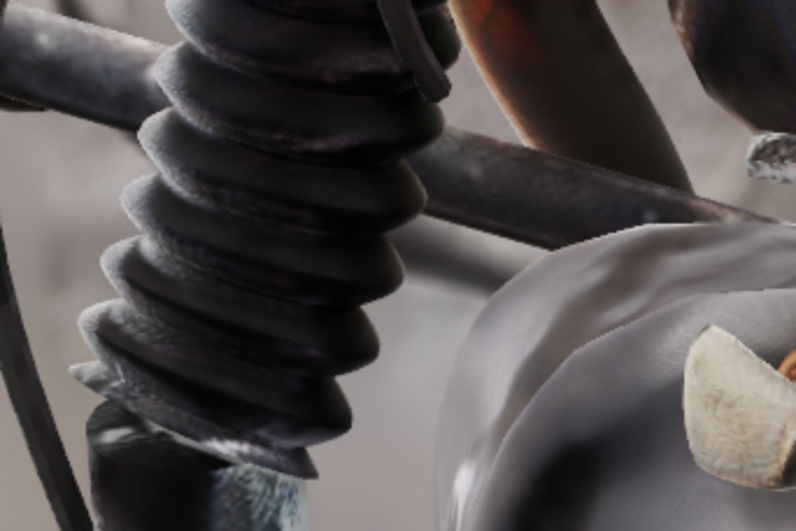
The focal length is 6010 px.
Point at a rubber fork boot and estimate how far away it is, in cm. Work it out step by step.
Pixel: (231, 282)
Edge pixels: (137, 137), (423, 210)
Size in pixels = sqrt((423 - 137)^2 + (210 - 137)^2) = 295 px
True size ≈ 5.6 cm
Distance from the camera = focal length * true size / size in pixels = 6010 * 5.6 / 295 = 114.1 cm
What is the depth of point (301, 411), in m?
1.133
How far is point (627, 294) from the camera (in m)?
1.241
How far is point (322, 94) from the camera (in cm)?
111.8
